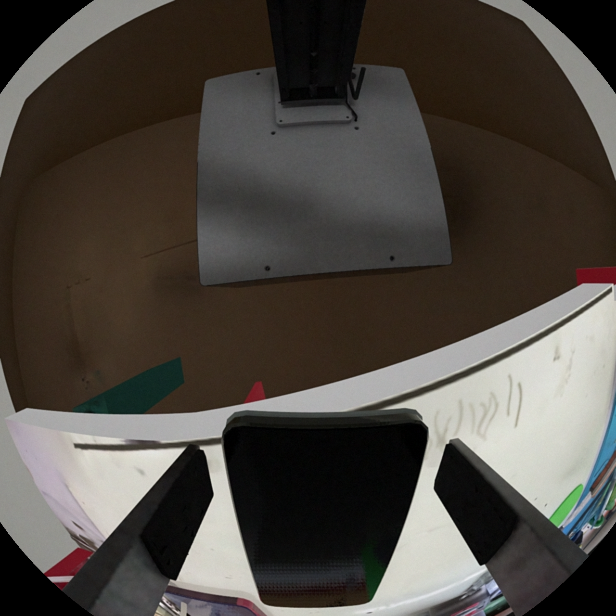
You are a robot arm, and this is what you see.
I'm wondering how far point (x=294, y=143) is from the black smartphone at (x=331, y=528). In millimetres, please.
It comes to 601 millimetres.
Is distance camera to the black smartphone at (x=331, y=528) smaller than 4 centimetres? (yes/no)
No.
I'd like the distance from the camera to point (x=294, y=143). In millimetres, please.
481 millimetres or so.
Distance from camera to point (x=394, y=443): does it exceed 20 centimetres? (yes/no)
No.
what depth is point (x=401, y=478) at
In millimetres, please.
Around 79 millimetres.
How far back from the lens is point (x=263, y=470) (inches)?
3.1 inches.
